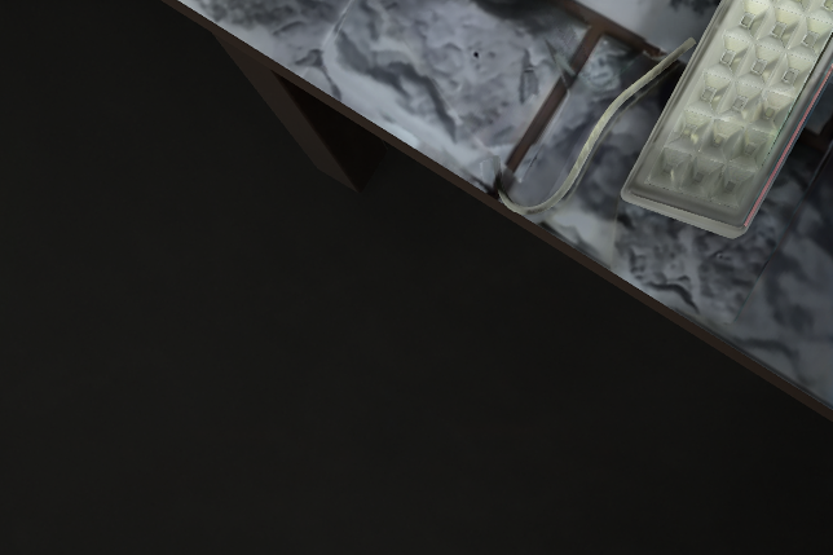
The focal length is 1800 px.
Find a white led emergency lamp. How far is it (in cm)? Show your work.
Position in the image: (709, 111)
Opposite edges: (681, 73), (799, 135)
Span in the image = √((799 - 681)² + (135 - 73)²) = 133 px
Physical span ≈ 4.8 cm
Distance = focal length × physical span / span in the image = 1800 × 4.8 / 133 = 65.0 cm
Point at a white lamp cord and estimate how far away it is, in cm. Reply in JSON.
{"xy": [521, 210], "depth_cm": 68.4}
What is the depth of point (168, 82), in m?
1.503
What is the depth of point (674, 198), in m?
0.656
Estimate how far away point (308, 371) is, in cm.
145.2
